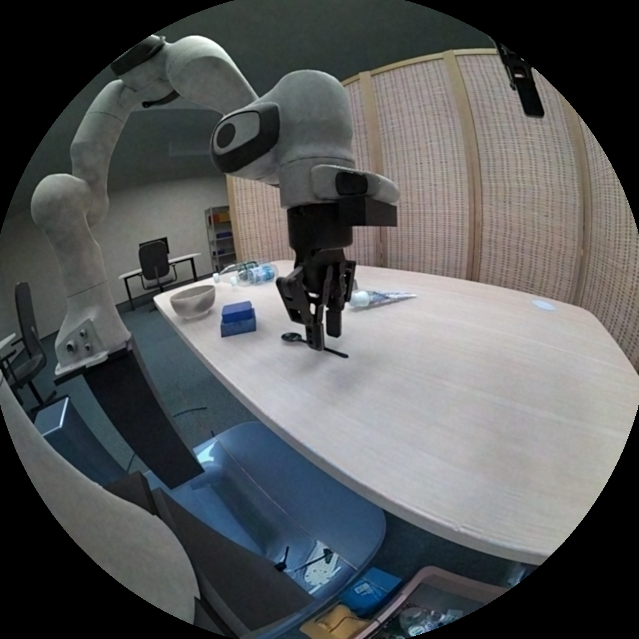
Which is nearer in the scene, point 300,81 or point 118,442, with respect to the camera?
point 300,81

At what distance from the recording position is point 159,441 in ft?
1.41

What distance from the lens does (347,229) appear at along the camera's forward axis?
226mm

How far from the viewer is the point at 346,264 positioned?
0.30 m

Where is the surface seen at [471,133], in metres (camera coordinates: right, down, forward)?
(0.590, -0.723, 0.530)

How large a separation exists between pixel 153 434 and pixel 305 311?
1.744 ft

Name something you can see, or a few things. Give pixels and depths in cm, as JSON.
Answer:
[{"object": "bowl", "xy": [203, 302], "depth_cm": 46.3}, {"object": "clear bottle", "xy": [270, 274], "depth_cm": 74.2}, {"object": "blue block", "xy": [238, 324], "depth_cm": 38.3}, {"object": "floral toothpaste tube", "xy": [373, 296], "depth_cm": 44.9}]

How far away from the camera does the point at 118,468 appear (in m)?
0.23

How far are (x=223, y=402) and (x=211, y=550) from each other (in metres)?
1.20

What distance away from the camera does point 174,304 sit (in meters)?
0.44

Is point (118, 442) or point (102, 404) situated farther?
point (118, 442)

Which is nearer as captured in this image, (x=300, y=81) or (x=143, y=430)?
(x=300, y=81)

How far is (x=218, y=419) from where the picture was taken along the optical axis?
1062mm

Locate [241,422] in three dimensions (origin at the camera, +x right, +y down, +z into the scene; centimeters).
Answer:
(-40.0, 53.1, 104.4)

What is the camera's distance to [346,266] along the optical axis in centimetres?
30.5

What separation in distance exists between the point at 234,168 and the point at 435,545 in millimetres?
1052

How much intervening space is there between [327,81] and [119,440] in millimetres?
1634

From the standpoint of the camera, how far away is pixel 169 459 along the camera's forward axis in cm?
45.1
